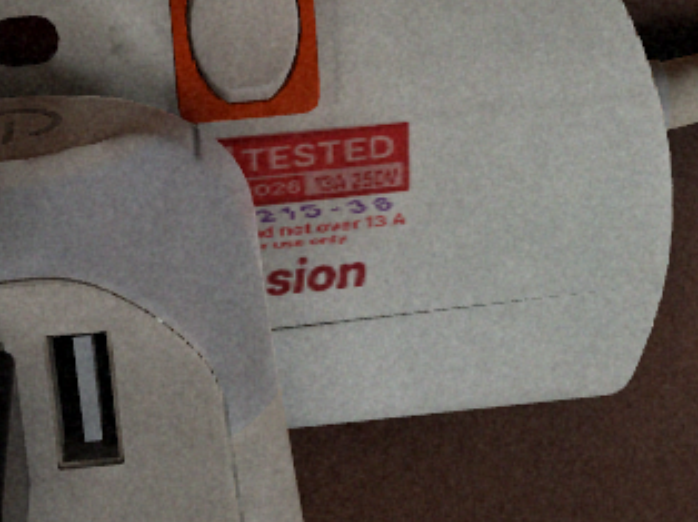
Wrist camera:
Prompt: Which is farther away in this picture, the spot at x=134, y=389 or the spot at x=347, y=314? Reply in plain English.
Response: The spot at x=347, y=314 is the farther one.

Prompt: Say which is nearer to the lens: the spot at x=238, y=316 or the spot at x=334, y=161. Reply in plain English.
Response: The spot at x=238, y=316 is nearer the lens.

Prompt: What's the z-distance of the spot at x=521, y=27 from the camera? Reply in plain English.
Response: 0.186 metres or so.

